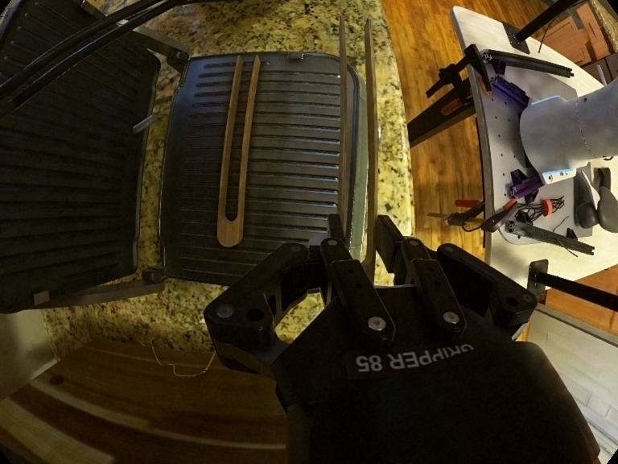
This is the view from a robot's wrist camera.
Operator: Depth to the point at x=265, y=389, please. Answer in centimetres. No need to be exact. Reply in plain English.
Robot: The point at x=265, y=389 sits about 28 centimeters away.
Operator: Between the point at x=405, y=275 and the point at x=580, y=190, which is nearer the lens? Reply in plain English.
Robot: Going with the point at x=405, y=275.
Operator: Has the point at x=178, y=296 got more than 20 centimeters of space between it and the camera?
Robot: Yes.
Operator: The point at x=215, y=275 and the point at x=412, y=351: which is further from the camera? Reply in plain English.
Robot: I think the point at x=215, y=275.
